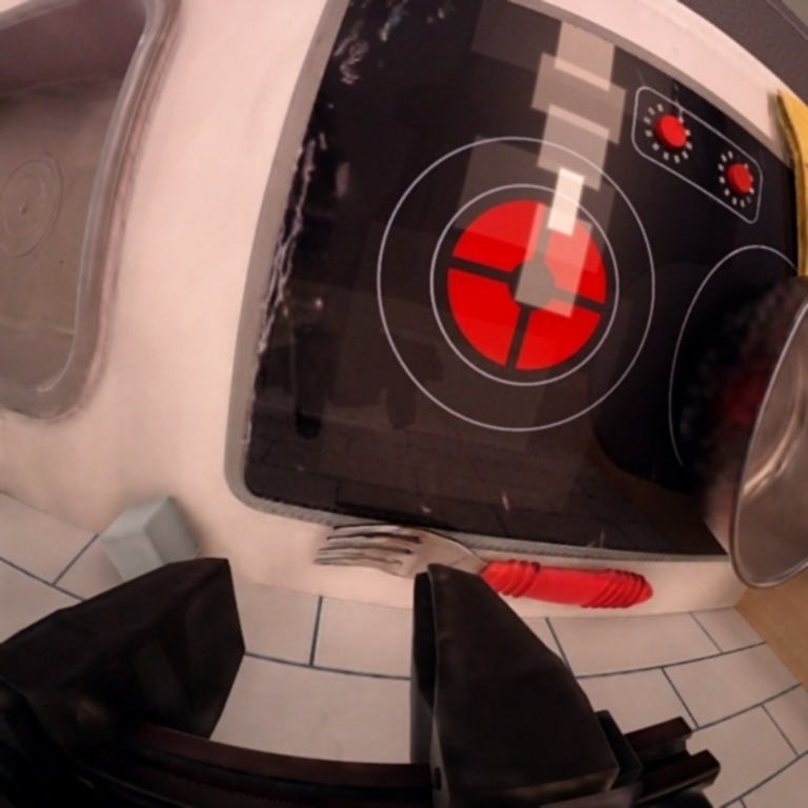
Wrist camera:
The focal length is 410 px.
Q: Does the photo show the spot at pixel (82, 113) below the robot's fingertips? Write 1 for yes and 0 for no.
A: 0.
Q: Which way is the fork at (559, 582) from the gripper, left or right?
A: Right, that's it.
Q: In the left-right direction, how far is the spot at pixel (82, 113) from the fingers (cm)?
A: 15.8 cm to the left, roughly.
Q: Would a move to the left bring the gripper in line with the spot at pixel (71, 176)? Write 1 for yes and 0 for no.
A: 1
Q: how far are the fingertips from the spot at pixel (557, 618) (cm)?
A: Distance is 13.9 cm.
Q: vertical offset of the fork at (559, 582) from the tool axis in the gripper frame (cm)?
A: It's 3.2 cm down.
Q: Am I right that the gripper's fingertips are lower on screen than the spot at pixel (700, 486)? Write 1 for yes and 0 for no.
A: 1.
